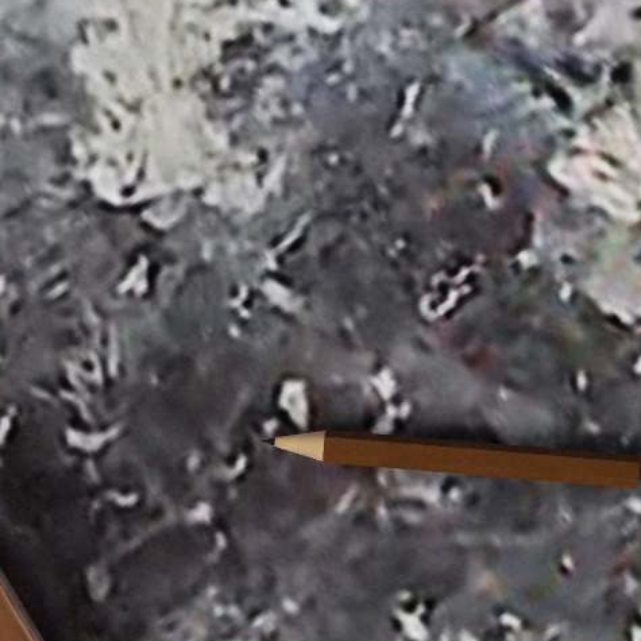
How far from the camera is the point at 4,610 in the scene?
2.532 ft

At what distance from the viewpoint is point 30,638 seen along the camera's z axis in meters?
0.77

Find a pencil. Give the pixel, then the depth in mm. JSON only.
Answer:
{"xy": [382, 450], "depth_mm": 783}

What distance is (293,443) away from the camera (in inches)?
30.93

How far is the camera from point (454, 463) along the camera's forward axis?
782mm
